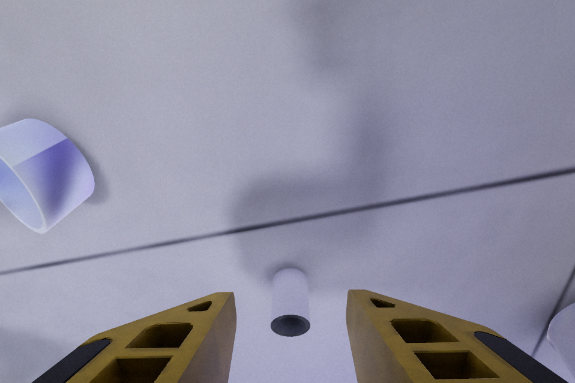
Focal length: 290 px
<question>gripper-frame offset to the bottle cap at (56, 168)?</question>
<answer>2.9 inches to the left, 1.6 inches up and 0.7 inches forward, relative to the hand.</answer>
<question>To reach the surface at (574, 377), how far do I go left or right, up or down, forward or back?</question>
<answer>5.6 inches to the right, 2.9 inches down and 0.9 inches forward, gripper frame.</answer>
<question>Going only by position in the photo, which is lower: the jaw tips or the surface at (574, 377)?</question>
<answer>The surface at (574, 377) is lower in the photo.</answer>
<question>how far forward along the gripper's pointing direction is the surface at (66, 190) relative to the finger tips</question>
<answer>About 0.7 inches, forward only.</answer>
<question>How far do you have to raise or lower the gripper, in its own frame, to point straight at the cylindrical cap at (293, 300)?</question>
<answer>The gripper's vertical error to the cylindrical cap at (293, 300), expressed in its own frame, is 0.7 inches down.</answer>
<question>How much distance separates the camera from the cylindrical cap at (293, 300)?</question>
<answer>4.7 inches.</answer>
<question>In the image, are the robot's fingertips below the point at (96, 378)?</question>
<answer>No.</answer>
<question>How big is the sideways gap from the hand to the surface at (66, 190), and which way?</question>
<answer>Estimate: 2.9 inches to the left.</answer>
